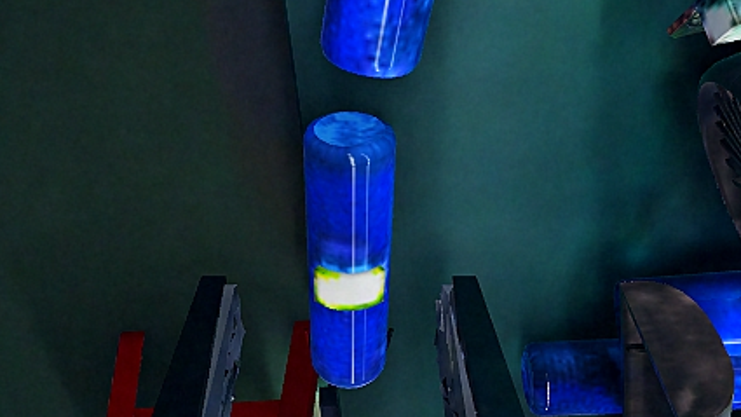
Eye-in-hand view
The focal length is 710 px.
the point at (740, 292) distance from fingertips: 8 cm.
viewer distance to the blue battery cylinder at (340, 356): 16 cm.
